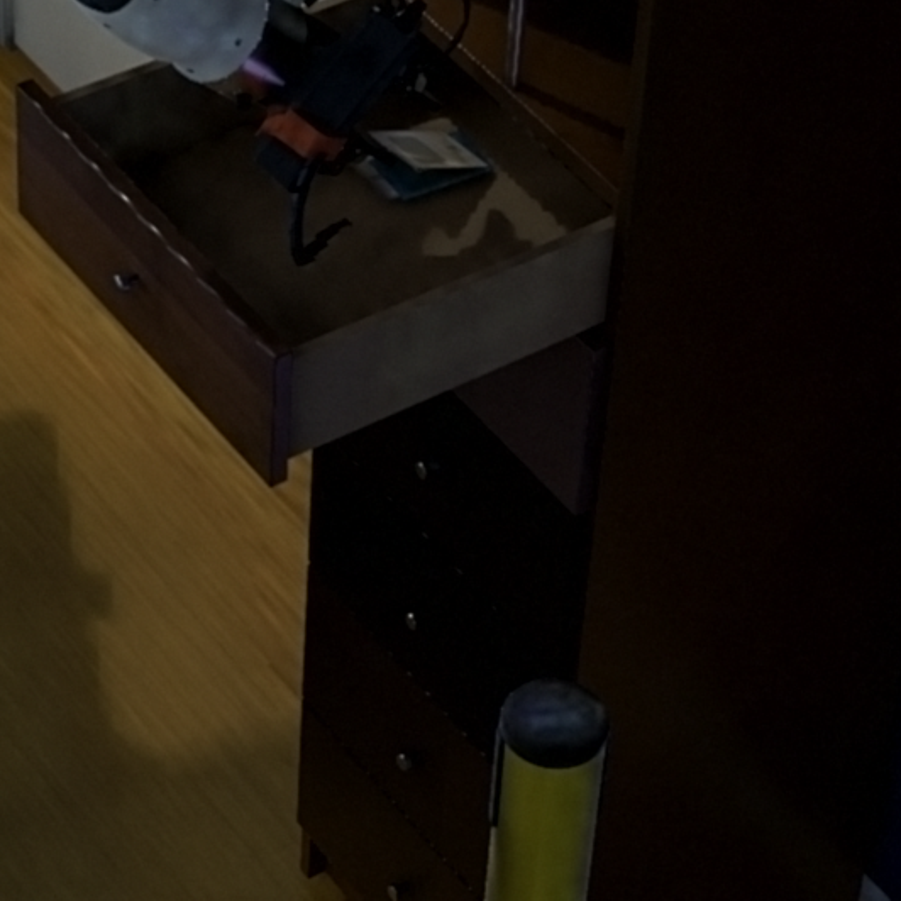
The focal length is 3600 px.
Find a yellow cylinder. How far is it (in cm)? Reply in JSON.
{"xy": [537, 751], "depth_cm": 228.7}
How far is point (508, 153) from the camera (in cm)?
279.4
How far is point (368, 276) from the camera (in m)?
2.67
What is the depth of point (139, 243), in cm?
255.0
